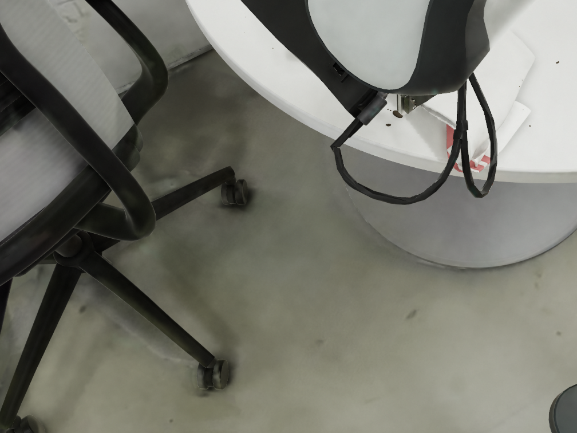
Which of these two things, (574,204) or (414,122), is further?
(574,204)

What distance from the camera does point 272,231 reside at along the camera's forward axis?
142.5 centimetres

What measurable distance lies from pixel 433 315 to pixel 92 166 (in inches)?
30.00

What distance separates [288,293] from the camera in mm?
1358

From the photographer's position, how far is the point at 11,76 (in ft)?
2.284

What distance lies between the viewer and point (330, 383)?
1.267m

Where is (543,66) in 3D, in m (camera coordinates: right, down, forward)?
(0.264, -0.155, 0.631)

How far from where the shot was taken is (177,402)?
4.282 feet

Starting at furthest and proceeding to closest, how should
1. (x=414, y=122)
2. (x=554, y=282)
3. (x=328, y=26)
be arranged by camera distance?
(x=554, y=282) > (x=414, y=122) > (x=328, y=26)

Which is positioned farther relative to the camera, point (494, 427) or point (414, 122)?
point (494, 427)

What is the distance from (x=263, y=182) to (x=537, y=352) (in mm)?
702

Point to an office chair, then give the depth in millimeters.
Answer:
(51,191), 881 millimeters

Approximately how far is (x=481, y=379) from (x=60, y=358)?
89.4 cm

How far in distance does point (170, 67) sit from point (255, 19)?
0.988 m

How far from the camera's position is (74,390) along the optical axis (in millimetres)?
1354

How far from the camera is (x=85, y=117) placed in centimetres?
85.9

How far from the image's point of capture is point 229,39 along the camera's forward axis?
0.714 m

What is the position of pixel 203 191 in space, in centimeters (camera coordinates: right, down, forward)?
(-18.7, -5.6, 137.6)
